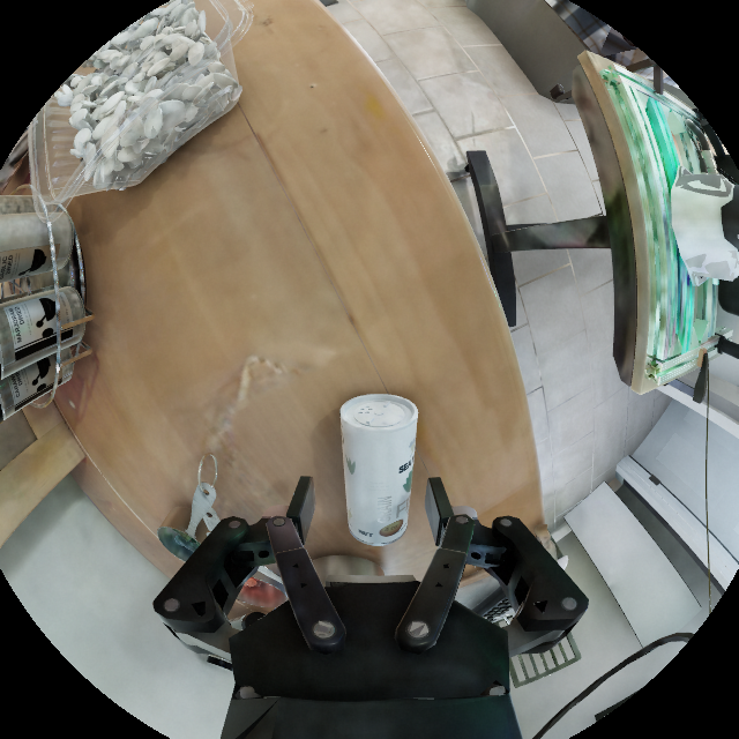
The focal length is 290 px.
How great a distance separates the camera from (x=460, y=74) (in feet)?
2.263

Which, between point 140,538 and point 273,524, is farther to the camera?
point 140,538

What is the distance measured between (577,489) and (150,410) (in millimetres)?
2103

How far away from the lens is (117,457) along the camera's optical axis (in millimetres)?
189

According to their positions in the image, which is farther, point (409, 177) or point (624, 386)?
point (624, 386)

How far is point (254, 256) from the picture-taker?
0.465 ft

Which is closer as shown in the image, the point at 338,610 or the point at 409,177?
the point at 338,610

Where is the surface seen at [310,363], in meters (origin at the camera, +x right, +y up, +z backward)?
(-0.034, 0.004, -0.163)

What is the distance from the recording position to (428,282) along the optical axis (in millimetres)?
150

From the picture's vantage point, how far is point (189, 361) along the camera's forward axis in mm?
161

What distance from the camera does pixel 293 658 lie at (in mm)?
48

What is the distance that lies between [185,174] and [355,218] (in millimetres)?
111

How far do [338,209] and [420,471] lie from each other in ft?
0.569

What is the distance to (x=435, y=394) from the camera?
172 millimetres

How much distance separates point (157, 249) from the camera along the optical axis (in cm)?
13.5

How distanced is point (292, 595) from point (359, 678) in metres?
0.033

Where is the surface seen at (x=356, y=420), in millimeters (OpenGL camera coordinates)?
(-7, -26, -146)
